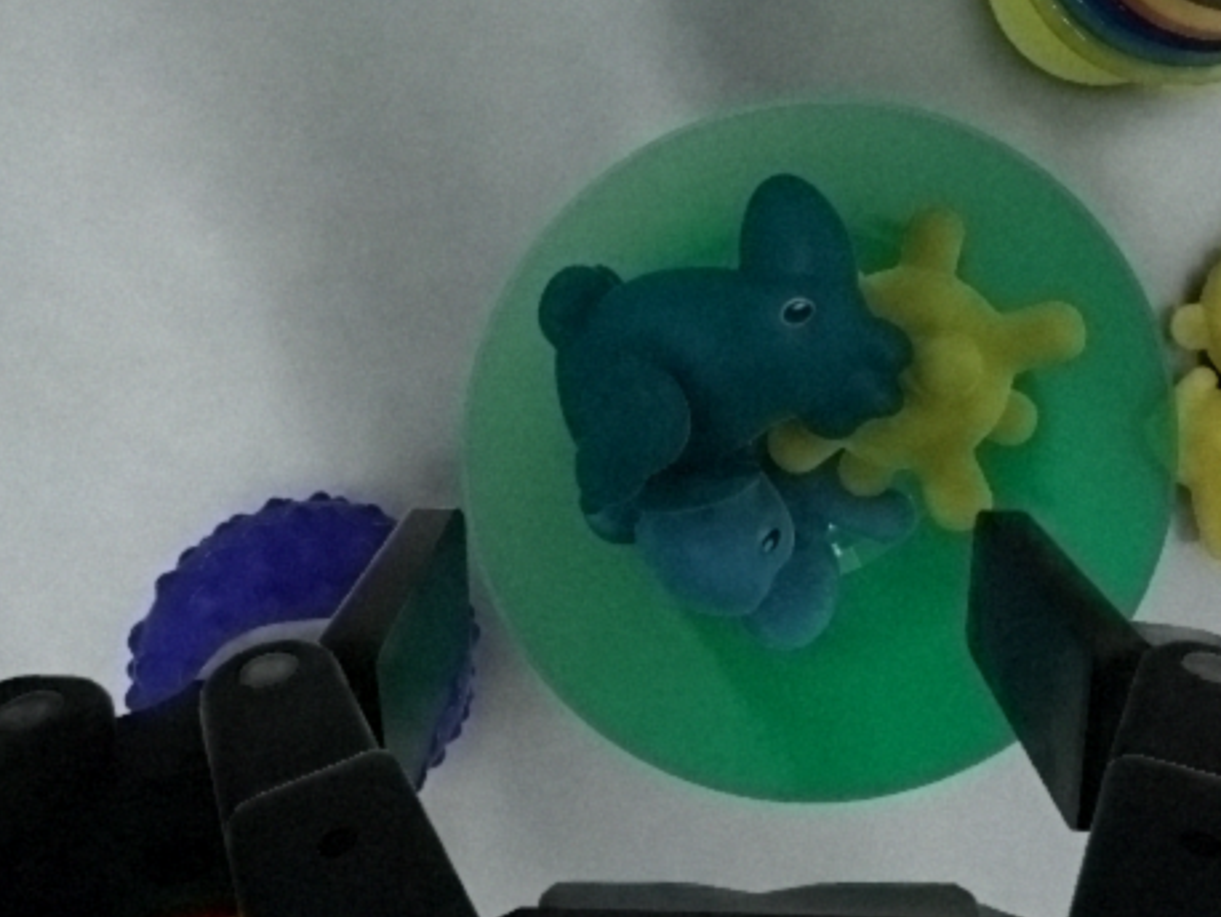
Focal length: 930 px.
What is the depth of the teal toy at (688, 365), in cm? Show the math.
Actual span ≈ 6.8 cm
Opposite edges: (565, 420), (860, 289)
Apparent span = √((860 − 565)² + (420 − 289)²) = 323 px
Depth = focal length × actual span ÷ apparent span = 930 × 6.8 ÷ 323 = 19.6 cm
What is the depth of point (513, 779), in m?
0.293
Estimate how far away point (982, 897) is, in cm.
29.7
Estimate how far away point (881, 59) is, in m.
0.269
